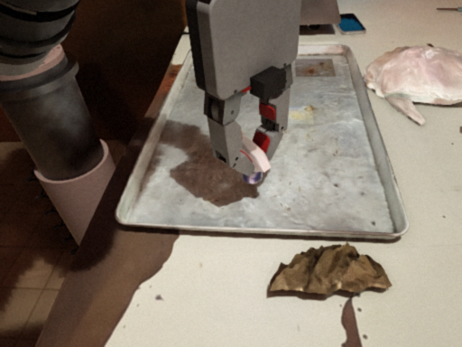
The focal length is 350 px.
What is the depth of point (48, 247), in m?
1.64
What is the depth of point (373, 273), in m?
0.46
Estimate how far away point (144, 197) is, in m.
0.62
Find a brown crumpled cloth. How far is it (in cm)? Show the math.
Pixel: (328, 266)
Endpoints: (274, 274), (379, 264)
Apparent size = sqrt((379 - 274)^2 + (274 - 264)^2) = 105 px
Physical size: about 14.5 cm
Distance from the camera = focal length * physical size / apparent size = 350 * 14.5 / 105 = 48.3 cm
